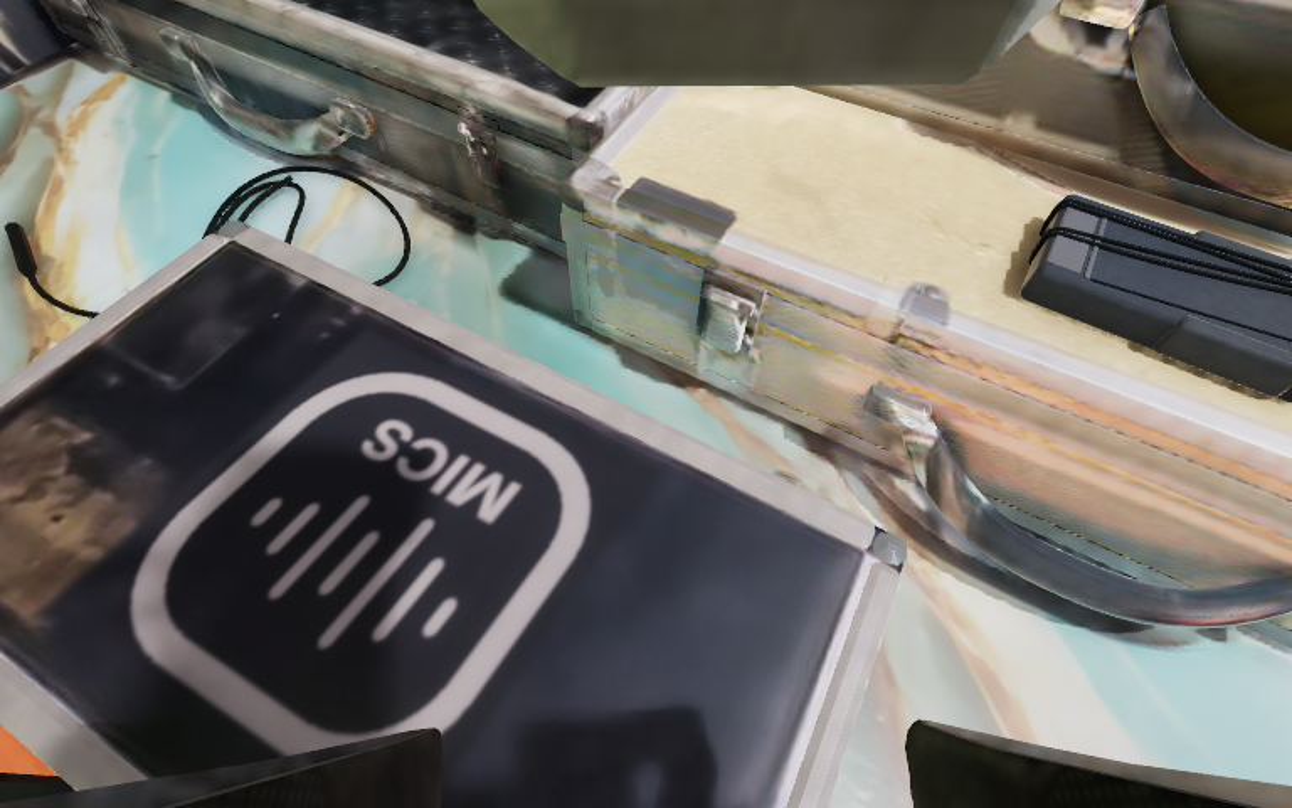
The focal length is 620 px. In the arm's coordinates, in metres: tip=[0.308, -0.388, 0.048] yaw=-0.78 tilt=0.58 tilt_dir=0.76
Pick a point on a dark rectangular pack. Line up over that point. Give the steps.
Dark rectangular pack: at (1227, 307)
Spot straight below the gripper: (659, 780)
Error right in the picture ≈ 0.187 m
Error up in the picture ≈ 0.133 m
Picture right, in the arm's axes = (cos(yaw), sin(yaw)) = (cos(-0.78), sin(-0.78)) = (0.711, -0.703)
Picture up, in the arm's axes = (-sin(yaw), cos(yaw)) = (0.703, 0.711)
Move = error right * picture right + error up * picture up = 0.187 * (0.711, -0.703) + 0.133 * (0.703, 0.711) = (0.226, -0.037) m
Target = tip + move = (0.308, -0.388) + (0.226, -0.037) = (0.534, -0.425) m
Length of the move = sqrt(0.226^2 + (-0.037)^2) = 0.229 m
Lined up before moving (within 0.02 m)? 0.229 >= 0.02, so no
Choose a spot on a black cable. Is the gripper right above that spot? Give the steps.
Black cable: at (216, 219)
Spot straight below the gripper: (659, 780)
Error right in the picture ≈ -0.256 m
Error up in the picture ≈ 0.287 m
Picture right, in the arm's axes = (cos(yaw), sin(yaw)) = (cos(-0.78), sin(-0.78)) = (0.711, -0.703)
Picture up, in the arm's axes = (-sin(yaw), cos(yaw)) = (0.703, 0.711)
Move = error right * picture right + error up * picture up = -0.256 * (0.711, -0.703) + 0.287 * (0.703, 0.711) = (0.020, 0.384) m
Target = tip + move = (0.308, -0.388) + (0.020, 0.384) = (0.328, -0.004) m
Length of the move = sqrt(0.020^2 + 0.384^2) = 0.385 m
Lined up (within 0.02 m)? 0.385 >= 0.02, so no
